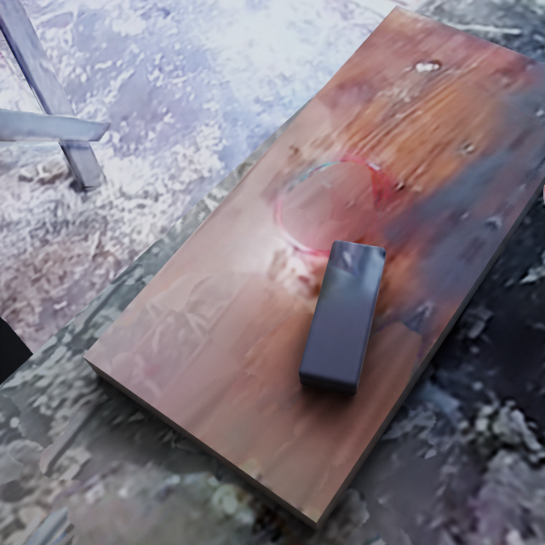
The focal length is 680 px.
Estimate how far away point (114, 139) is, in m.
1.51
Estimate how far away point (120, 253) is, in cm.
134.6
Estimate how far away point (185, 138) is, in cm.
148.7
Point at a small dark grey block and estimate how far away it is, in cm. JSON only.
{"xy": [329, 348], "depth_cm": 34.6}
